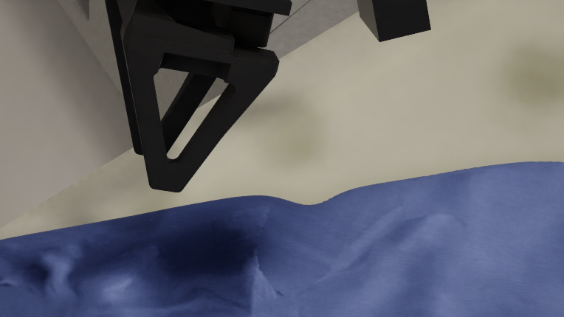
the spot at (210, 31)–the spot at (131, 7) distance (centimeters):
3.6
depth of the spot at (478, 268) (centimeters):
76.7
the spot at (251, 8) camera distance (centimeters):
68.4
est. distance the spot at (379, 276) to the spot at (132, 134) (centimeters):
13.3
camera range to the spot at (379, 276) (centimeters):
76.0
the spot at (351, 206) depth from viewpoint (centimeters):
79.0
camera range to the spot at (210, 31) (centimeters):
70.1
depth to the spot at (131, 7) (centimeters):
70.1
